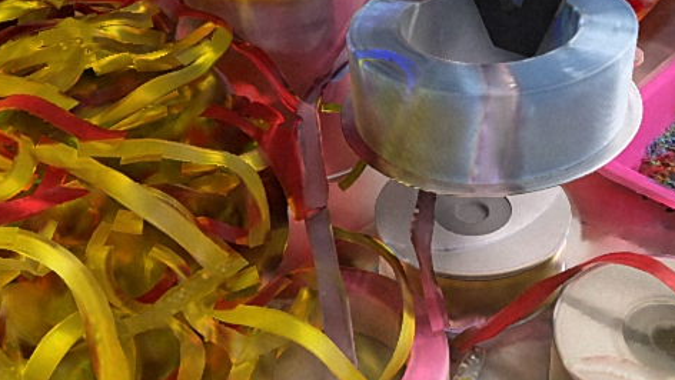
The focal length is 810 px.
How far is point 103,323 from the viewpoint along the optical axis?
18.7cm

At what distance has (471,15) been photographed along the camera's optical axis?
249 mm

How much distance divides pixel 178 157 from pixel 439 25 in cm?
8.9

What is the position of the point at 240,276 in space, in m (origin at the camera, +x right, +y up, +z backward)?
(-0.027, -0.025, -0.236)

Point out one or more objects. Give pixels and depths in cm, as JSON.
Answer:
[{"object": "light blue ribbon roll", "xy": [526, 139], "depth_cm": 20.0}]

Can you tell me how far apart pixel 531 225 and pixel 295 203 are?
8.3cm

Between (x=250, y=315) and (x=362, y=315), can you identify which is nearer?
(x=250, y=315)

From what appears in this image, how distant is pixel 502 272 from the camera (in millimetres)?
256

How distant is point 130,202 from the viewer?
0.724ft

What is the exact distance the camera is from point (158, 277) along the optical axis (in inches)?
9.60

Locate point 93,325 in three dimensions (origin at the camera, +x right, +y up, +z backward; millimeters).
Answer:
(-54, -30, -185)

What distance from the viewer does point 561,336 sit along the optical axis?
23.4cm

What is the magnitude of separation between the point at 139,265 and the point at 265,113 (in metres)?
0.062

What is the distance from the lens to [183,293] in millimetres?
223

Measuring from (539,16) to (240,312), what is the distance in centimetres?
11.8

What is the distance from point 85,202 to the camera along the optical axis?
23.0 cm

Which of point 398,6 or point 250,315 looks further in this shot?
point 398,6
